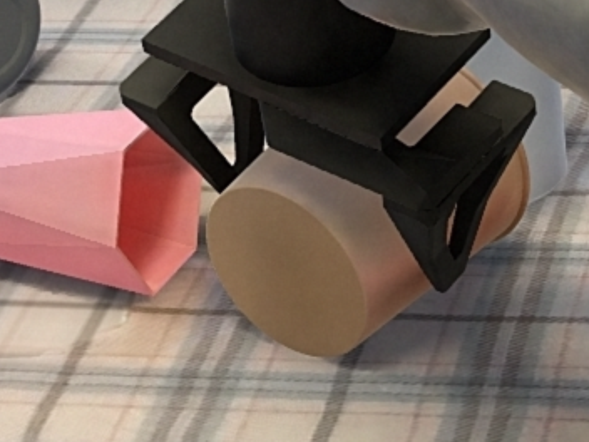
**Question:** For this image, determine the depth of point (x=447, y=116). Use centimeters. A rough figure will do.
**Answer:** 88

**Question:** What's the camera's distance to the pink faceted cup located at (x=77, y=203) (centimeters)? A rough figure will do.
**Answer:** 97

**Question:** Point (x=474, y=143) is how far from the camera (centimeters)? A rough figure will do.
**Answer:** 87

**Question:** Please report the distance between the lens and point (x=62, y=240). Use centimeters. A rough figure will do.
**Answer:** 98

**Question:** What depth does the camera see point (x=91, y=138) at (centimeters)? A rough figure will do.
**Answer:** 98

**Question:** What's the depth of point (x=345, y=332) in this frame (centimeters)? A rough figure will do.
**Answer:** 92

**Question:** Checking: how far is point (x=179, y=181) from my camera right now (centimeters)? A rough figure will do.
**Answer:** 102

